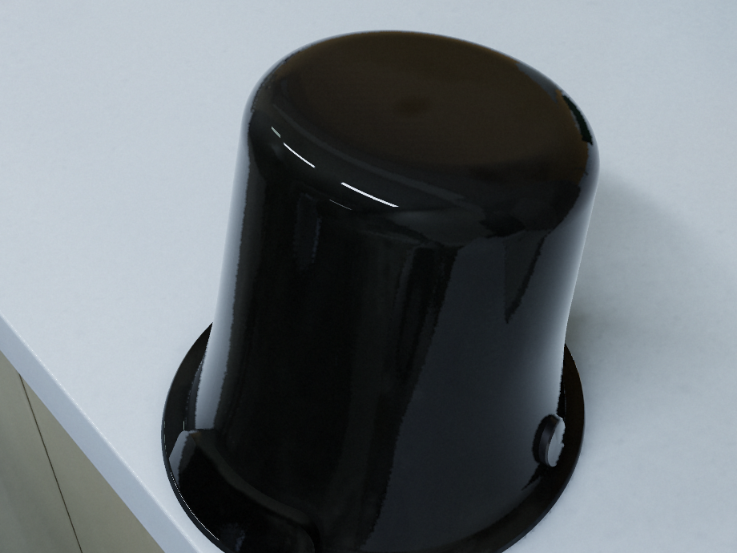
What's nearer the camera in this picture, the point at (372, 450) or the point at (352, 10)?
The point at (372, 450).
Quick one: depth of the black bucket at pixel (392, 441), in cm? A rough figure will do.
About 53 centimeters.
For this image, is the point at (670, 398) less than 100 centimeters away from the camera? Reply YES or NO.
YES.
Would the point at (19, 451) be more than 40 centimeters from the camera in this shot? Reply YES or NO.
YES.
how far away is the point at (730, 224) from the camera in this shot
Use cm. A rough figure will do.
About 68 centimeters.
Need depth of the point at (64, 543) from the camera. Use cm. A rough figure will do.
About 94 centimeters.
